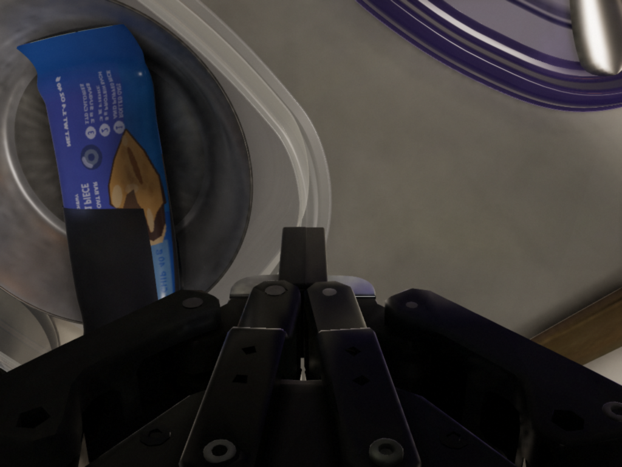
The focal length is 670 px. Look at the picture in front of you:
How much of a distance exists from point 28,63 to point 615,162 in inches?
9.12

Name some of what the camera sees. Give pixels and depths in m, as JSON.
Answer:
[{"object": "blue packet", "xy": [106, 69], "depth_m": 0.254}]

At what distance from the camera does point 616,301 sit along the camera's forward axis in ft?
0.893

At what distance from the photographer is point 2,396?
4.70 inches

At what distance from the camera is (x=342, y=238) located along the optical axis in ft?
0.937

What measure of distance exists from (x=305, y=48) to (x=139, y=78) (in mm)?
64

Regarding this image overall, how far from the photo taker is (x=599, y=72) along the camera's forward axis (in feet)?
0.775

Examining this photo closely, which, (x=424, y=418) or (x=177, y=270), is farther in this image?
(x=177, y=270)

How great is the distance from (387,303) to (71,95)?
16.9 cm

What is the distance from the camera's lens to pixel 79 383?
124 millimetres

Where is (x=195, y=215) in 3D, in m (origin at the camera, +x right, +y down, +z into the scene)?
(-0.049, -0.008, 0.285)

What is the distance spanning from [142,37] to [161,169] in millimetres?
49

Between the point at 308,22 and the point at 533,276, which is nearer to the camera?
the point at 308,22

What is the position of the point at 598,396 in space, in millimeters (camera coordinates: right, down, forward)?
(51, 29, 119)

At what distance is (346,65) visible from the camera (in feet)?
0.838

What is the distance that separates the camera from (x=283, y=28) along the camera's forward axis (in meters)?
0.253

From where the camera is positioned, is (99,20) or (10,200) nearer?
(99,20)

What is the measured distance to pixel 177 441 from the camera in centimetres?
11.2
